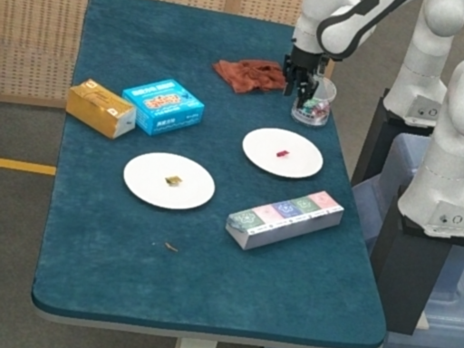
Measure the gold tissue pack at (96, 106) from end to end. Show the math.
Real size ≈ 17.8 cm
Endpoints: (69, 90), (133, 129)
Size in pixels = √((133 − 69)² + (129 − 90)²) = 75 px
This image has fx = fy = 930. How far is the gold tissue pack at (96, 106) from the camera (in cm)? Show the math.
Distance = focal length × real size ÷ size in pixels = 930 × 17.8 ÷ 75 = 220.7 cm
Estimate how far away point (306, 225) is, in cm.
207.7
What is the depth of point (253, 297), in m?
1.88
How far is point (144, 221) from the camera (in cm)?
198.8
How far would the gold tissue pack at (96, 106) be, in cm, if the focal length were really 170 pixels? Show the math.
Distance = focal length × real size ÷ size in pixels = 170 × 17.8 ÷ 75 = 40.3 cm
